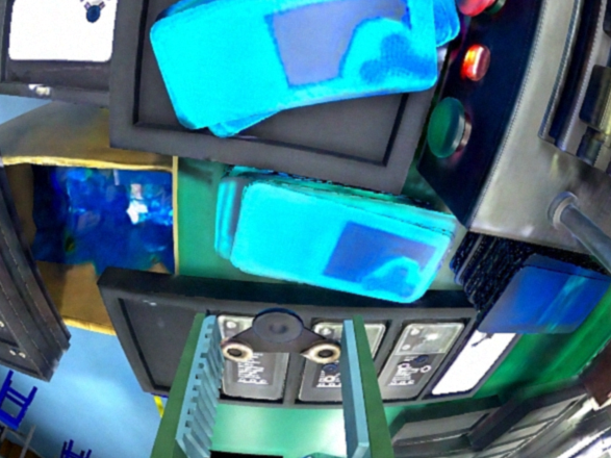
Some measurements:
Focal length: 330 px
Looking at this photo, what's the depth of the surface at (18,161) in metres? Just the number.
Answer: 0.373
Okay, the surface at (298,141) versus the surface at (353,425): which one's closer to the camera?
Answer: surface at (353,425)
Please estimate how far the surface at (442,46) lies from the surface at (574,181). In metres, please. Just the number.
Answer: 0.115
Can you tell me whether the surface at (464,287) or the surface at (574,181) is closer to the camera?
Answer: surface at (574,181)
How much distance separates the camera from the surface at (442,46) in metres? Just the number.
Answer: 0.172
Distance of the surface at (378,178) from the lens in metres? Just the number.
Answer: 0.221
